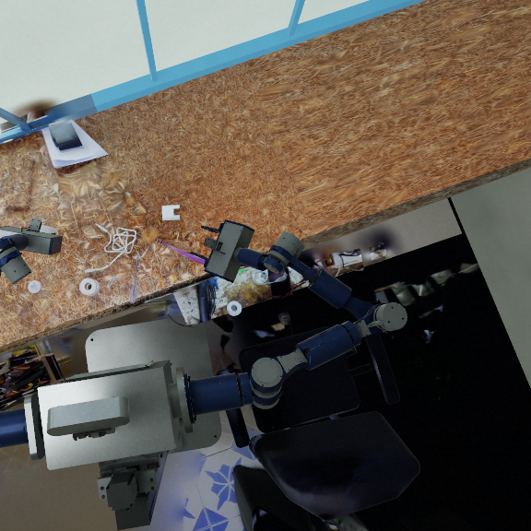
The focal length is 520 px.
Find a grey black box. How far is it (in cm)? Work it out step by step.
Position in the image: (64, 142)
Endpoints: (61, 126), (72, 151)
Apparent size = √((72 − 61)² + (151 − 126)²) = 27 px
Physical size ≈ 8.1 cm
Distance = focal length × physical size / apparent size = 520 × 8.1 / 27 = 156.0 cm
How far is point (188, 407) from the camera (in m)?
1.182
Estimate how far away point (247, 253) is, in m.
1.338
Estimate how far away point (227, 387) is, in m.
1.206
